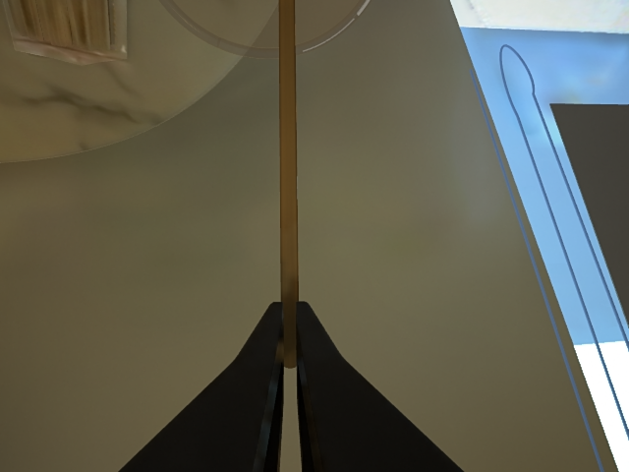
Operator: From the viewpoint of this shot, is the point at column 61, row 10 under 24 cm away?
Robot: No
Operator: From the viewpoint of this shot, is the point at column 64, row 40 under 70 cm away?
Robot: Yes
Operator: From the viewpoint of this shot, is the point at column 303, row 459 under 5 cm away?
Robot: No
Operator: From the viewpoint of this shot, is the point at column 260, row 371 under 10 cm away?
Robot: Yes
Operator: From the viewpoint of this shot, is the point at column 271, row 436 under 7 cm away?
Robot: No
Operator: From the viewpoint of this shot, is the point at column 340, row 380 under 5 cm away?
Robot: No
